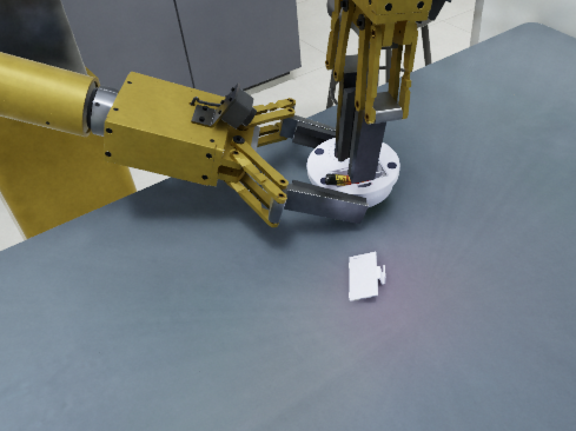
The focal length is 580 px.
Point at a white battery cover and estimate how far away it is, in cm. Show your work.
Pixel: (359, 276)
Edges: (349, 276), (384, 276)
Span in the image = 384 − 349 = 35 px
True span ≈ 2.9 cm
Distance = focal length × true span ÷ span in the image = 580 × 2.9 ÷ 35 = 48.1 cm
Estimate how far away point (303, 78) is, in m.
2.266
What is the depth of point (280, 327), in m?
0.449
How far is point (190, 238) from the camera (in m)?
0.522
